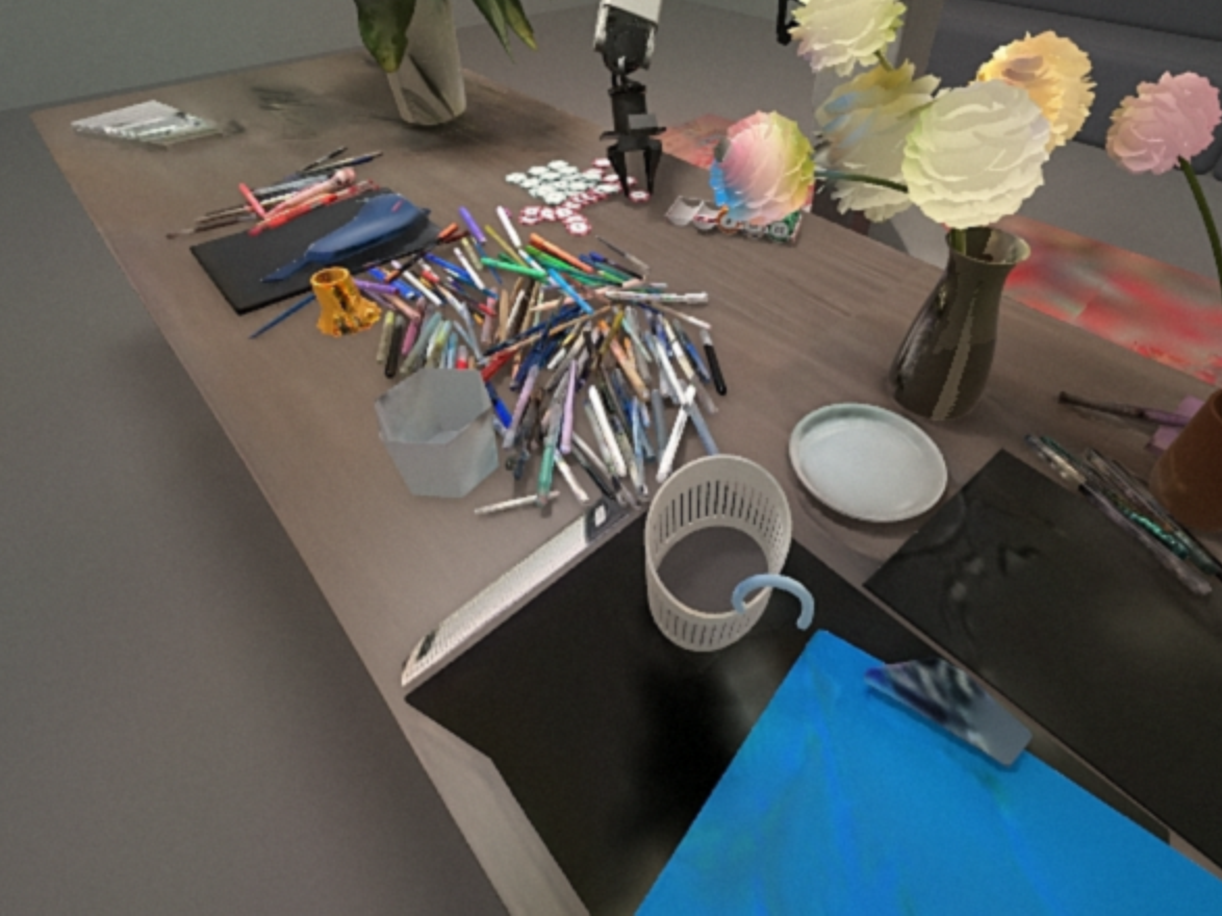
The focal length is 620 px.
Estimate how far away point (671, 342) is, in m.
0.78
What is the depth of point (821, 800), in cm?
41.5
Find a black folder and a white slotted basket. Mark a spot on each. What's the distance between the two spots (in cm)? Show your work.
Black folder: at (1202, 731), depth: about 45.6 cm
White slotted basket: at (696, 571), depth: about 54.8 cm
Gap in the image plane: about 37.9 cm
Depth gap = 54.8 - 45.6 = 9.2 cm
Distance = sqrt(gap in the image plane^2 + depth gap^2) = sqrt(37.9^2 + 9.2^2) = 39.0 cm
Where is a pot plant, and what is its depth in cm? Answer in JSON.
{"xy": [404, 26], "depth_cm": 110.0}
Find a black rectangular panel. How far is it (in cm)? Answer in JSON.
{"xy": [638, 708], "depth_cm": 46.5}
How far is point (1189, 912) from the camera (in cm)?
37.5
